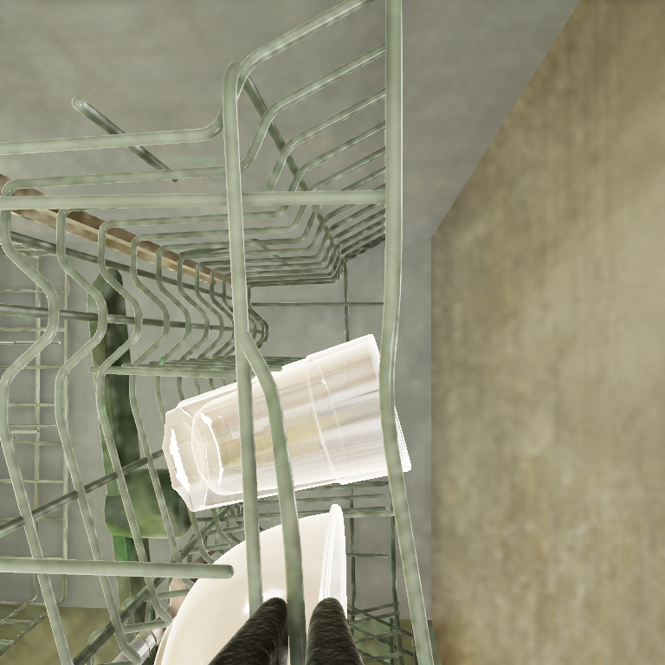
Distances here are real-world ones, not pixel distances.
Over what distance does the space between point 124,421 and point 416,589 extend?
225 mm

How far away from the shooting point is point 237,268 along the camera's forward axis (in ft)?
0.470

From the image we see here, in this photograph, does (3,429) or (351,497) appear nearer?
(3,429)

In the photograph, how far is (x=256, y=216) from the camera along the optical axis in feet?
0.819

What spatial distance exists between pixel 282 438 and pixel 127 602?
22.1cm

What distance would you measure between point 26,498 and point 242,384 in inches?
4.25

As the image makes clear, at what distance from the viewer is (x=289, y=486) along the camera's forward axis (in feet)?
0.395

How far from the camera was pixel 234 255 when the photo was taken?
0.470ft

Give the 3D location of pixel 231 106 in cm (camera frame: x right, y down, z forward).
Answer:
(-2.8, -6.2, 14.4)

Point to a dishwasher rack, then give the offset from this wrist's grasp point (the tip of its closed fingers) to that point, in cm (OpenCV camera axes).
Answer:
[135, 496], offset (-11.1, 3.0, 18.9)

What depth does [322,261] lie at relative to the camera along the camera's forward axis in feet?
1.345

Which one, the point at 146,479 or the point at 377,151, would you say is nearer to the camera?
the point at 377,151

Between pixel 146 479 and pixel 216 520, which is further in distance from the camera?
pixel 216 520

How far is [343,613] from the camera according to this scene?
11.4 centimetres

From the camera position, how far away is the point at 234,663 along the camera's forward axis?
9.3 centimetres

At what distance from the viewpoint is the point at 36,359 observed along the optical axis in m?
0.609

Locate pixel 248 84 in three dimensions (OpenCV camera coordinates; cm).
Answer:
(-2.6, -7.8, 16.6)

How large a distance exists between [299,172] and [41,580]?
196 mm
